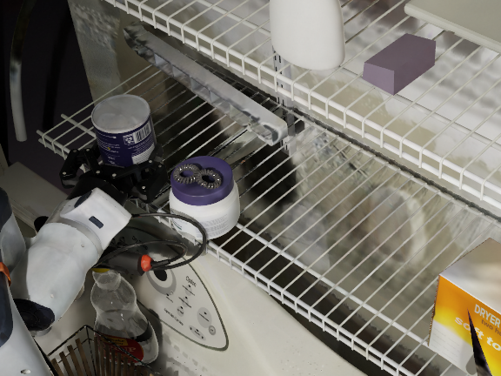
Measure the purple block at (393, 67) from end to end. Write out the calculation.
Physical span ≈ 8.3 cm
Opposite edges: (371, 84), (433, 40)
Span in the image = √((433 − 371)² + (84 − 40)²) = 76 px
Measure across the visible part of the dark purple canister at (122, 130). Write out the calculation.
Physical span ≈ 8.4 cm
Opposite edges: (96, 137), (153, 123)
Span in the image = √((153 − 96)² + (137 − 123)²) = 59 px
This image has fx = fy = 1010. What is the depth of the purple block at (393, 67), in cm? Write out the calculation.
Depth = focal length × physical span / span in the image = 1010 × 8.3 / 76 = 110.3 cm
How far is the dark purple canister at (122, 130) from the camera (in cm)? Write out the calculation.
Depth = focal length × physical span / span in the image = 1010 × 8.4 / 59 = 143.8 cm
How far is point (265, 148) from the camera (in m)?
1.85
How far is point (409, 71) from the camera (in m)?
1.09
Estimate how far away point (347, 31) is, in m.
1.51
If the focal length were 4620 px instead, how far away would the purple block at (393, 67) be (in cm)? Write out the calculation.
Depth = focal length × physical span / span in the image = 4620 × 8.3 / 76 = 504.6 cm
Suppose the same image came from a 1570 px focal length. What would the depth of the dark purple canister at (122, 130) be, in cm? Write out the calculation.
Depth = focal length × physical span / span in the image = 1570 × 8.4 / 59 = 223.5 cm
